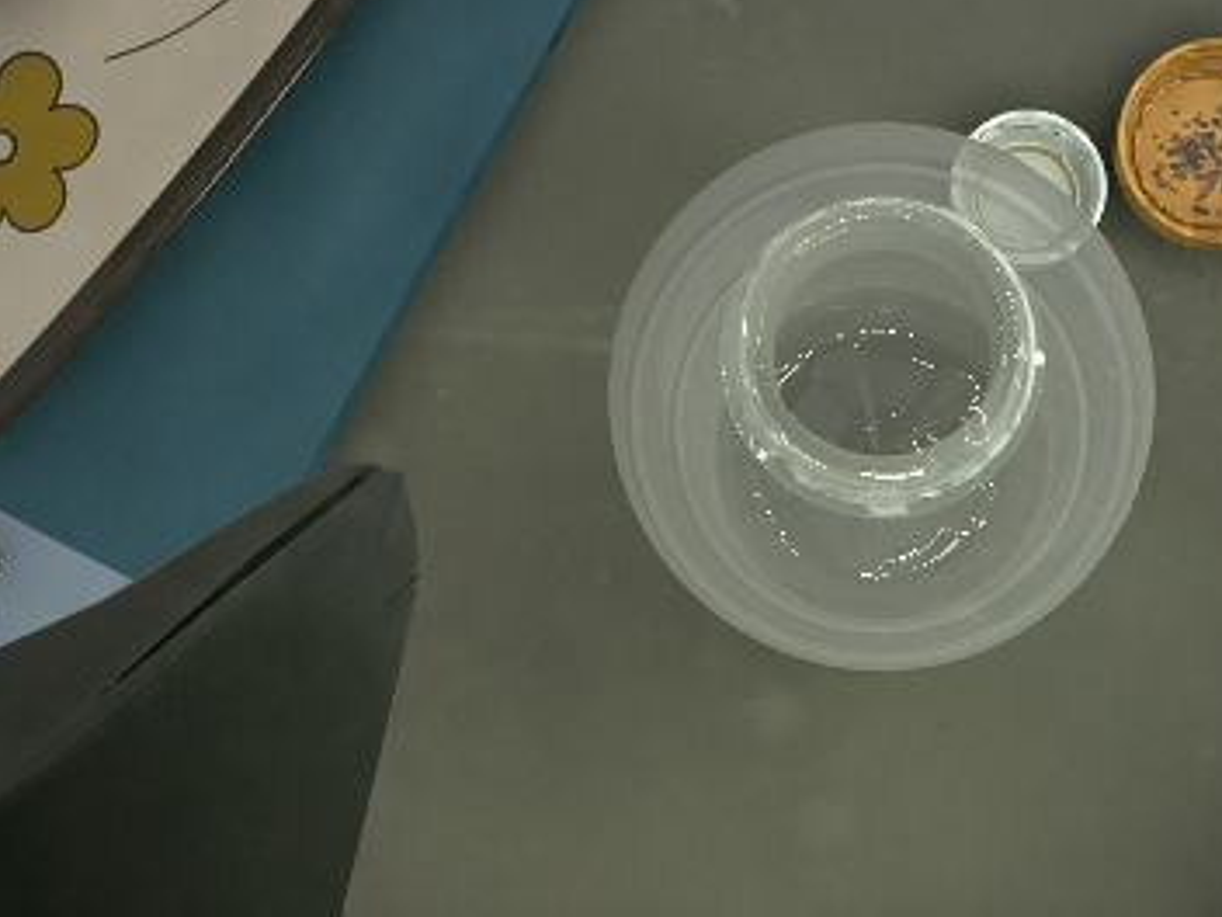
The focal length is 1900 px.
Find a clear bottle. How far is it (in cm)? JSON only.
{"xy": [939, 356], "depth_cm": 38.0}
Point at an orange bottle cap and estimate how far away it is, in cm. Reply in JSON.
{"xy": [1185, 133], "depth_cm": 38.3}
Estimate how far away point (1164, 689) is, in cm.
37.7
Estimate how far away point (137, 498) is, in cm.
37.4
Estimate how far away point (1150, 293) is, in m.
0.382
